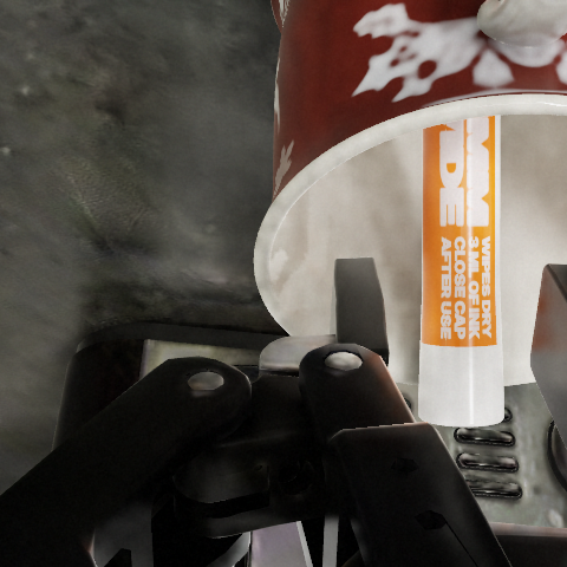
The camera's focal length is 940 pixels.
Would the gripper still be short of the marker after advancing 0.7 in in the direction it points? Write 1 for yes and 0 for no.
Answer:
1
